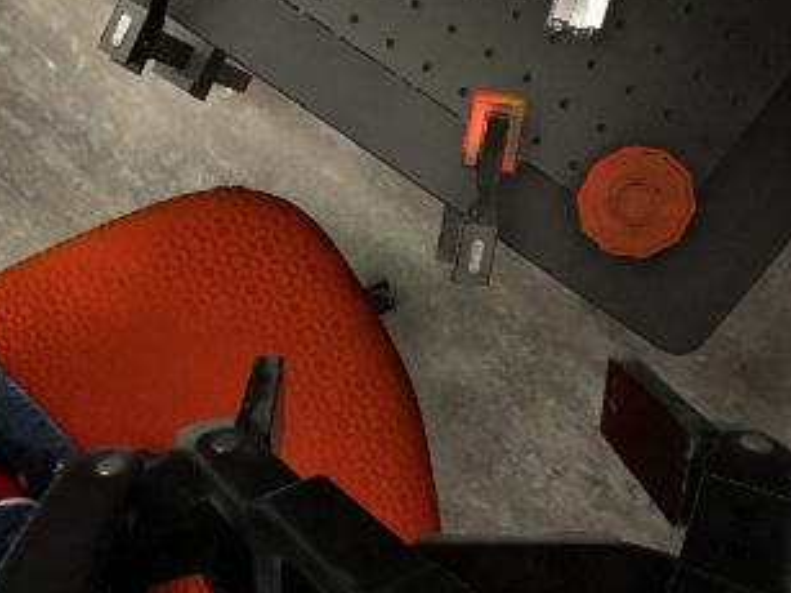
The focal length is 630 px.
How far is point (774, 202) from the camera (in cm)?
36.3
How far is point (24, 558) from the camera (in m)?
0.084
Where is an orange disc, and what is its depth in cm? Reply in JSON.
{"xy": [653, 210], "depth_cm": 35.2}
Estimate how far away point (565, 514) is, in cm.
116.7
